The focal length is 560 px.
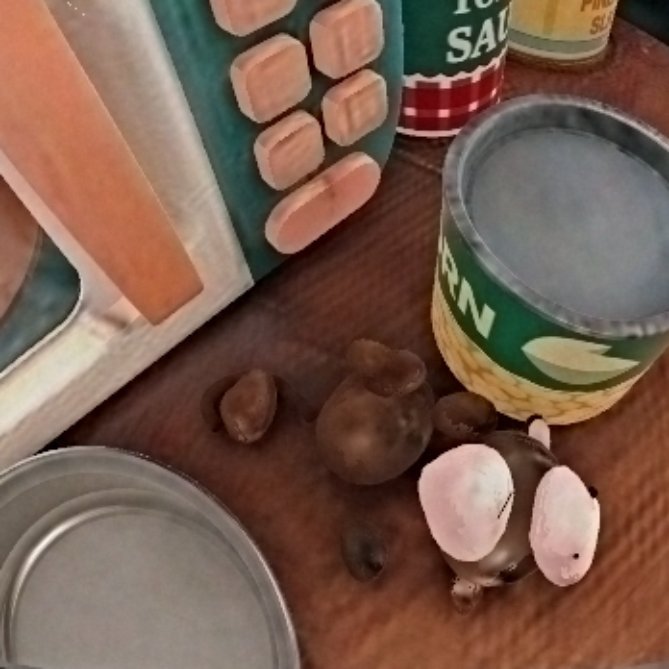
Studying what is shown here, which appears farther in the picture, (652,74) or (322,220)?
(652,74)

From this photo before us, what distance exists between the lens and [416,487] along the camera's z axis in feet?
0.451

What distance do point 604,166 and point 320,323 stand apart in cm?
8.9

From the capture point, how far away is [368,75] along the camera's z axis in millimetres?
127

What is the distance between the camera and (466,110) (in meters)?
0.182

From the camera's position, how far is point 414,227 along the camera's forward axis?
0.174 m

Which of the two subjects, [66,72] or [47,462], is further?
[47,462]

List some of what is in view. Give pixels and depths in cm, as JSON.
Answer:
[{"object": "toy", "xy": [514, 489], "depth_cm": 10.8}]

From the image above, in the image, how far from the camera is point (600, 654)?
0.112 meters

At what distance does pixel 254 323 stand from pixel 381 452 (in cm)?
6.1

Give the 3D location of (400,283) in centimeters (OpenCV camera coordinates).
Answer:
(2.0, -1.5, 16.5)

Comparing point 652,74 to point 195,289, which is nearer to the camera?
point 195,289

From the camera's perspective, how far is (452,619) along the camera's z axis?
0.397 ft

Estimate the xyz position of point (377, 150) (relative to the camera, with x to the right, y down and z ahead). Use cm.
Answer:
(1.3, -5.4, 15.7)

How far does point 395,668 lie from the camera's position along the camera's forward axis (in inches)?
4.61

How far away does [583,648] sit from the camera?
113mm

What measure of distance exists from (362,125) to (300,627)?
0.415 ft
